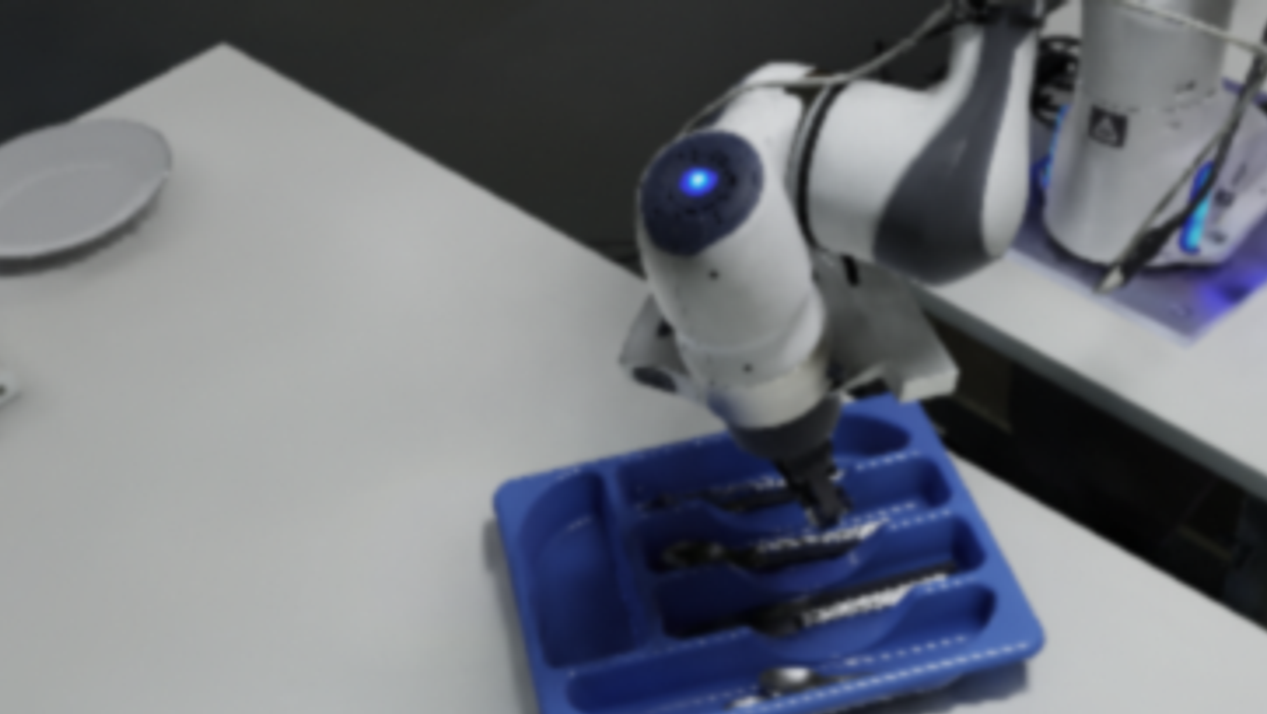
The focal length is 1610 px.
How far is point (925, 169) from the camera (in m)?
0.841
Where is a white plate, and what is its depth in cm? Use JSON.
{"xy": [26, 187], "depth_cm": 182.0}
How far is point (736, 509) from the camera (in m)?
1.277
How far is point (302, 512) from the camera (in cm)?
137.0
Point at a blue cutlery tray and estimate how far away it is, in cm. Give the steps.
Location: (565, 603)
Opposite edges: (522, 631), (986, 525)
Apparent size = √((986 - 522)² + (631 - 525)²) = 476 px
True size ≈ 34.7 cm
Distance = focal length × true size / apparent size = 1610 × 34.7 / 476 = 117.4 cm
